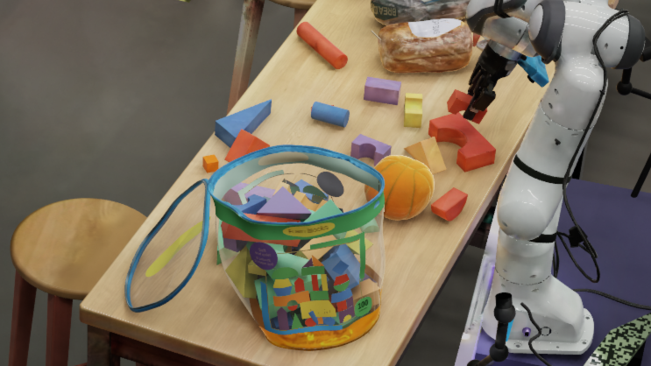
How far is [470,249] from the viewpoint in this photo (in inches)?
246.40

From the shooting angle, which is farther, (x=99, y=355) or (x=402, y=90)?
(x=402, y=90)

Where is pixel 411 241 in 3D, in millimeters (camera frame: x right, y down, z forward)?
(173, 117, 4644)

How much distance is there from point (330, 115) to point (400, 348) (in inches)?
27.80

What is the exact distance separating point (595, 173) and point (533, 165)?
7.556ft

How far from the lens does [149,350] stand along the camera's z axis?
4.434 meters

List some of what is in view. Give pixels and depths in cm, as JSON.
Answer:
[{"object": "toy bag", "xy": [326, 266], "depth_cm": 427.8}, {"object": "orange-tan triangle block", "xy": [420, 151], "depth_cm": 483.9}, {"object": "small red block", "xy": [456, 103], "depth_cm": 484.0}]

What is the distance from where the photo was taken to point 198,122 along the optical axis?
260.93 inches

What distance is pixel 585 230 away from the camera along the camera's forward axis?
4.894 meters

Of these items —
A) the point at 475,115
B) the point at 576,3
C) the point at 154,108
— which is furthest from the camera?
the point at 154,108

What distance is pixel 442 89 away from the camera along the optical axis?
507.9cm

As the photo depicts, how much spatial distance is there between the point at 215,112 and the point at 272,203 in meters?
2.342

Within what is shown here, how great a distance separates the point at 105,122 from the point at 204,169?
184.8 cm

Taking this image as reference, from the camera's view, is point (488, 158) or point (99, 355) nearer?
point (99, 355)

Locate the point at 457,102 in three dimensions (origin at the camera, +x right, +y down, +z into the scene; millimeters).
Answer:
(277, -170, 4838)

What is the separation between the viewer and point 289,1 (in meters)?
5.931

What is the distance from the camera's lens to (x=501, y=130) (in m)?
4.971

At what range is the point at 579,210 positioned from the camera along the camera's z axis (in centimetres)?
494.9
